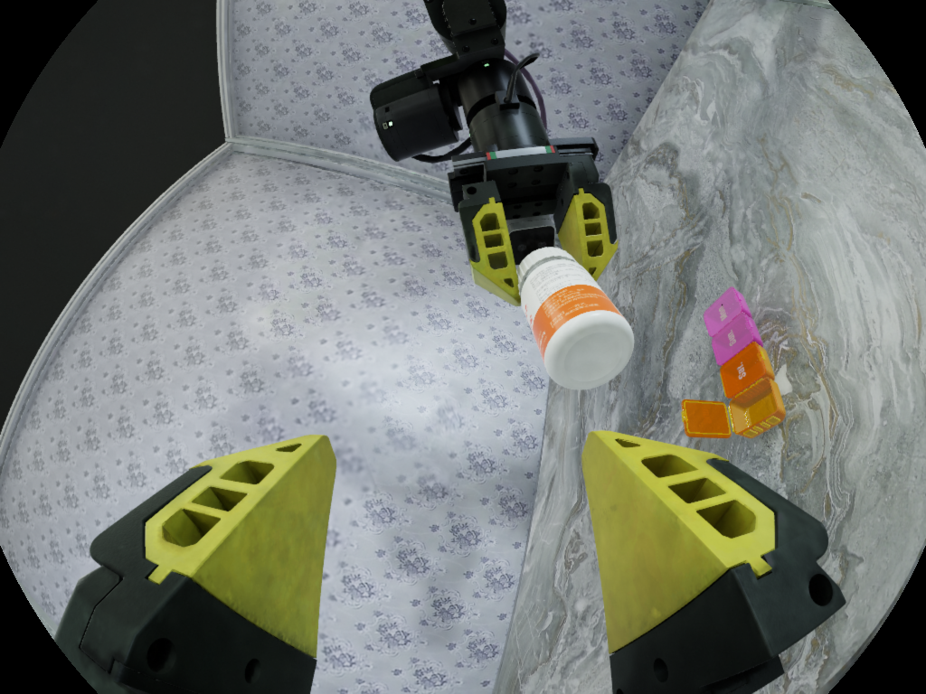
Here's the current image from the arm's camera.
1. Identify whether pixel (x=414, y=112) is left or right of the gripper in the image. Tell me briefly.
For pixel (x=414, y=112), it's left.
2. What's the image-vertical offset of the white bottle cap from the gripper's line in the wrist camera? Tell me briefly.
Shift 24 mm up to line up.
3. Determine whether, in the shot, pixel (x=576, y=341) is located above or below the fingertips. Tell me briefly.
In the shot, pixel (x=576, y=341) is above the fingertips.
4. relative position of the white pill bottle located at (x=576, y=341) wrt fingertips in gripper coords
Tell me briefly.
Head 49 mm right, 6 mm up and 53 mm forward.
